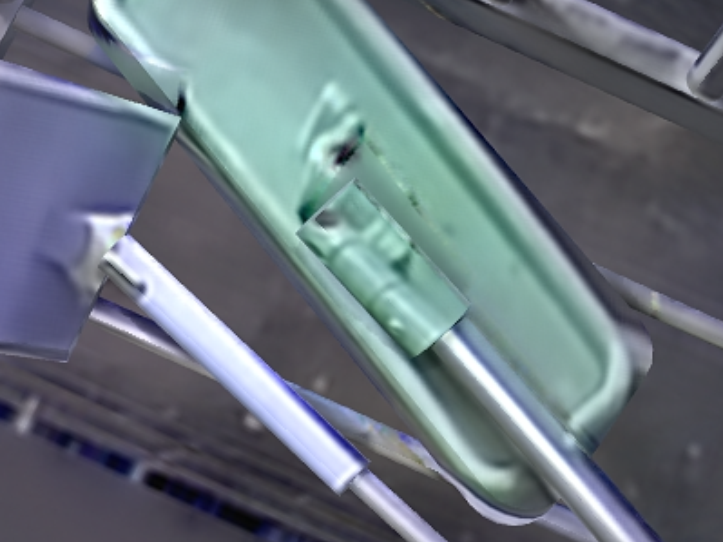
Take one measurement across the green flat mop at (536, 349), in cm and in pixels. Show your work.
True size ≈ 10.9 cm
Opposite edges: (420, 444), (612, 288)
Size in the image = √((612 − 420)² + (444 − 288)²) = 247 px
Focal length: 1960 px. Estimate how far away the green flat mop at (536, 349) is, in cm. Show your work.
Distance from the camera = focal length × true size / size in the image = 1960 × 10.9 / 247 = 86.5 cm
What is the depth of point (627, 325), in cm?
82.8
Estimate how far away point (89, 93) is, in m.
0.824
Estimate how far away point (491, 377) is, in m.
0.793
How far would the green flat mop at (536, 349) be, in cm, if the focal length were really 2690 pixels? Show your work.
Distance from the camera = focal length × true size / size in the image = 2690 × 10.9 / 247 = 118.7 cm
